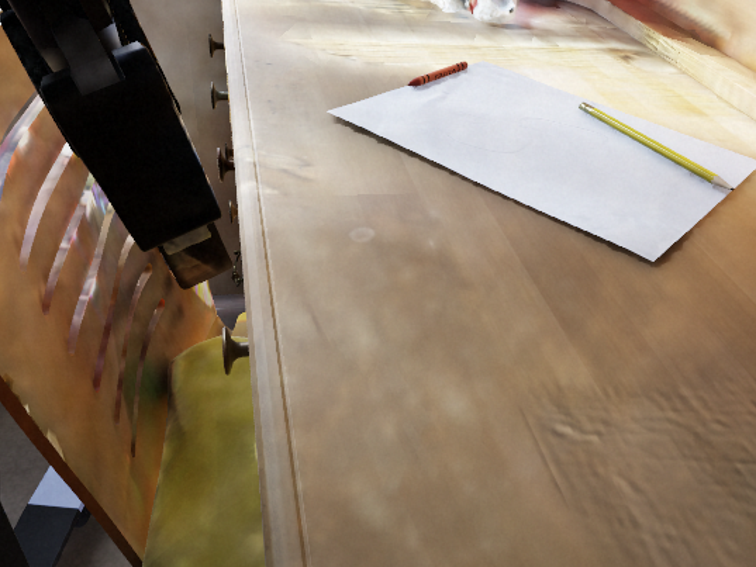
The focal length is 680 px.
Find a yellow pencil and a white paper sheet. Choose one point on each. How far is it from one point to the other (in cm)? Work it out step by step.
Yellow pencil: at (601, 116), depth ≈ 57.4 cm
White paper sheet: at (546, 130), depth ≈ 55.5 cm
Gap in the image plane ≈ 5.3 cm
Depth gap = 57.4 − 55.5 = 1.9 cm
Total distance = √(gap in the image plane² + depth gap²) = √(5.3² + 1.9²) = 5.6 cm
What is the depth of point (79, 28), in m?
0.172
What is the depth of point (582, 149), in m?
0.533
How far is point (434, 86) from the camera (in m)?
0.602
